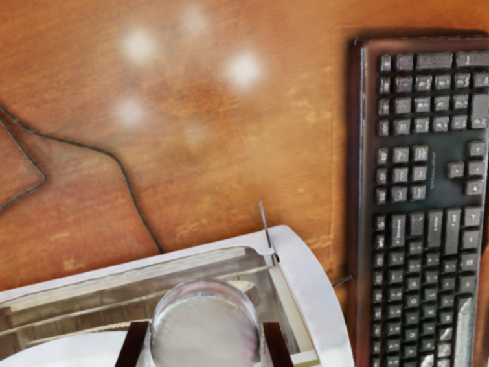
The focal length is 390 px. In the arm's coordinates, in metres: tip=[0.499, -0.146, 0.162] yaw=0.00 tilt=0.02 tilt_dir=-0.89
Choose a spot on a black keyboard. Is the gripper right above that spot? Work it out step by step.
Black keyboard: pixel (422, 202)
Where the gripper would land: (202, 188)
Gap right in the image ≈ 0.215 m
Gap up in the image ≈ -0.011 m
Image right, in the arm's axes = (cos(yaw), sin(yaw)) = (cos(0.00), sin(0.00)) = (1.000, 0.000)
Image up, in the arm's axes = (-sin(yaw), cos(yaw)) = (0.000, 1.000)
Move = gap right * image right + gap up * image up = 0.215 * (1.000, 0.000) + (-0.011) * (0.000, 1.000) = (0.215, -0.011) m
Target = tip + move = (0.499, -0.146) + (0.215, -0.011) = (0.714, -0.157) m
Length of the move = sqrt(0.215^2 + (-0.011)^2) = 0.215 m
Lined up (within 0.02 m)? 0.215 >= 0.02, so no
